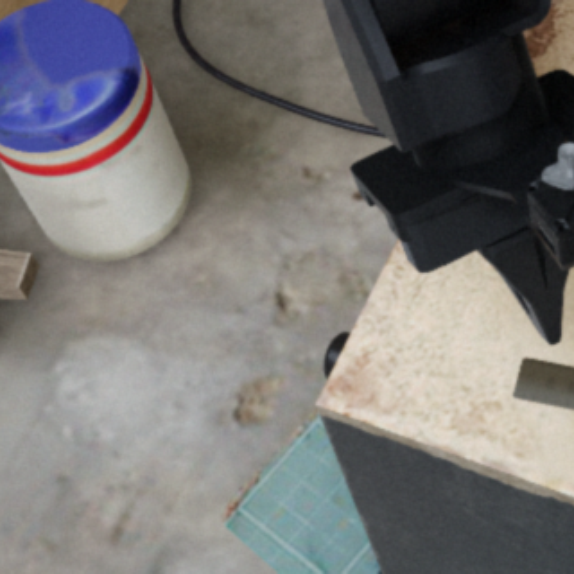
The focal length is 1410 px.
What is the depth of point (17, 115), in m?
0.969
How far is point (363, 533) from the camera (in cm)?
95.1
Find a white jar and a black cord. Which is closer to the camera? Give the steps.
White jar: at (76, 192), depth ≈ 101.7 cm
Black cord: at (280, 101), depth ≈ 115.7 cm
Depths: 101.7 < 115.7
Closer to the camera: white jar
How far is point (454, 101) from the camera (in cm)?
52.5
